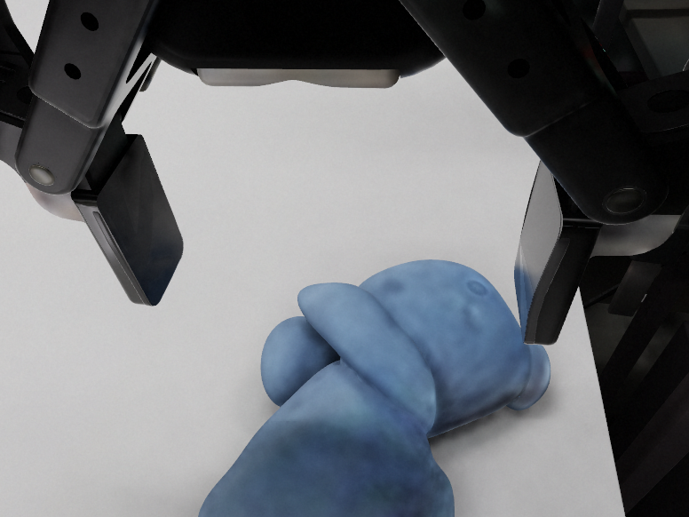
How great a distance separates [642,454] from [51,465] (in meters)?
0.59

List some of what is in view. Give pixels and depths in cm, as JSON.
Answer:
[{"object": "light blue plush toy", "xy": [400, 365], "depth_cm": 17.7}]

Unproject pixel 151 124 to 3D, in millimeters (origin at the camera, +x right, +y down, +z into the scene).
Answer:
(-147, -101, 388)

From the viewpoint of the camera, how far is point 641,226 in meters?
0.09

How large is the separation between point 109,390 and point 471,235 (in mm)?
200

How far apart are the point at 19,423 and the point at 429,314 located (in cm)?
18.6

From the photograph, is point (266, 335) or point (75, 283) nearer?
point (266, 335)

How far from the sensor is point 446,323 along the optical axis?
198 millimetres

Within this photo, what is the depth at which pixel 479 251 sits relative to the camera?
28.6 centimetres

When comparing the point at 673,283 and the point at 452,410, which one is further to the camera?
the point at 673,283

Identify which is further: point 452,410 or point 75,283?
point 75,283

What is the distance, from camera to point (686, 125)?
77mm

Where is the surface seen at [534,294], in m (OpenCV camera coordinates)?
(0.035, 0.007, 0.102)

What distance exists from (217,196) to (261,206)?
0.103 feet

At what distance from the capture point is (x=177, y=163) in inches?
13.90

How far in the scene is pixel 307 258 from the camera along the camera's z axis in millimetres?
288

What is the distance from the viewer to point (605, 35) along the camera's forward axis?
1.486 feet

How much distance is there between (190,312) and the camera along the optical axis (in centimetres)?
26.6
